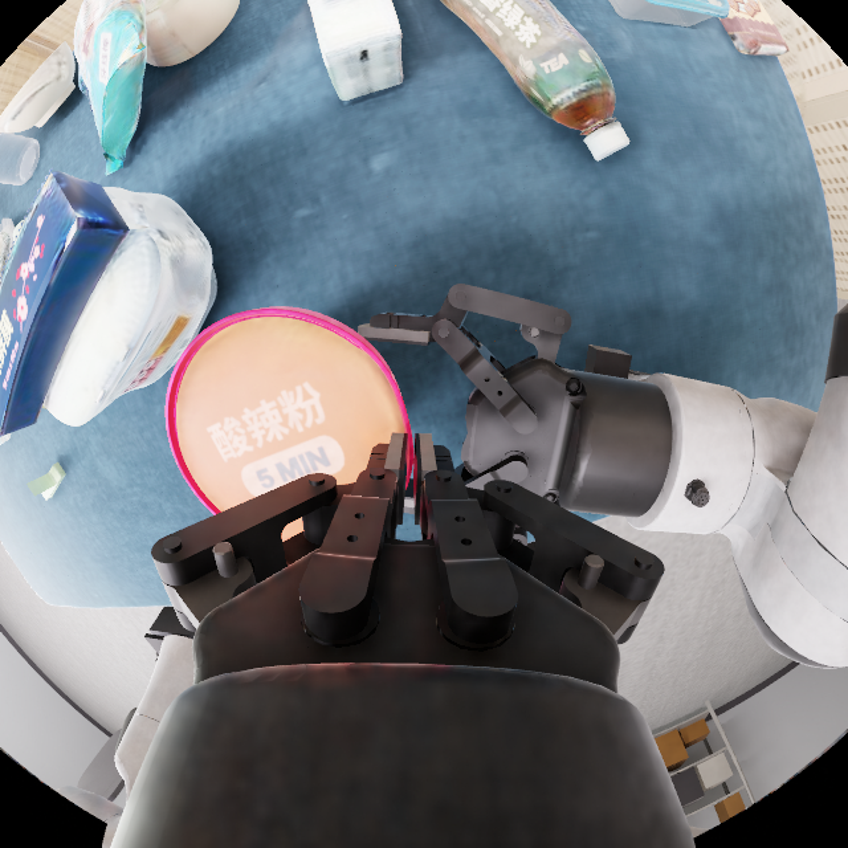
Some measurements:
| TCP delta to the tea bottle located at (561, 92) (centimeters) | 9 to the right / 21 up / 9 forward |
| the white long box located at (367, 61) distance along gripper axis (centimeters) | 8 |
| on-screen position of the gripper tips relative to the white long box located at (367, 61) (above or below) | below |
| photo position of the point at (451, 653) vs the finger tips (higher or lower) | lower |
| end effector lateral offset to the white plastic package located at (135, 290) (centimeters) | 15 to the left |
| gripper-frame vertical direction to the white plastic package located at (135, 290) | up |
